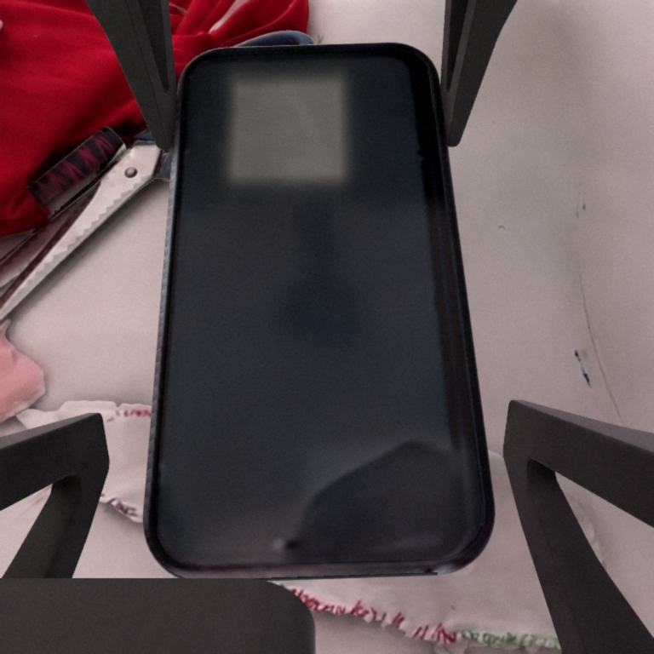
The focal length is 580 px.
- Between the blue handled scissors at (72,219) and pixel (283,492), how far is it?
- 21.9 cm
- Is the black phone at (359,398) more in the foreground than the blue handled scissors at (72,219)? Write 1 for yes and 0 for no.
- 1
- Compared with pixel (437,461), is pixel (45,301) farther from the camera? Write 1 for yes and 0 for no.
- 1
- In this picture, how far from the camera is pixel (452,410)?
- 14.4 cm
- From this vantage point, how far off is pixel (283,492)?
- 13.7 cm
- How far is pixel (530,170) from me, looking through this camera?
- 31.6 cm
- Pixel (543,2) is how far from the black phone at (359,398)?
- 34.0 cm
